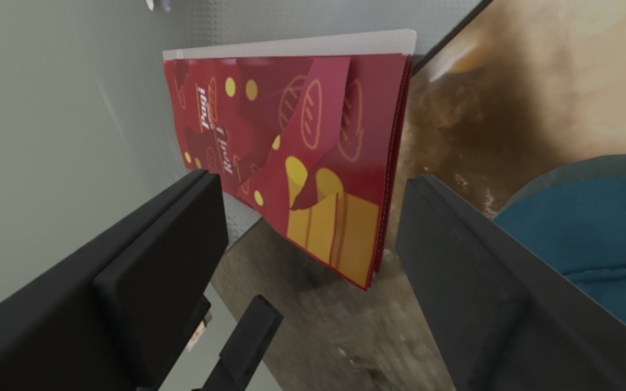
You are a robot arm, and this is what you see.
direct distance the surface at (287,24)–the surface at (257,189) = 10.6cm
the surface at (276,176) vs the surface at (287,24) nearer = the surface at (287,24)
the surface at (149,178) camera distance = 50.9cm
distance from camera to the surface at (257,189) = 19.8cm
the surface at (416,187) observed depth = 6.4cm
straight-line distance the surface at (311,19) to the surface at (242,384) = 19.8cm
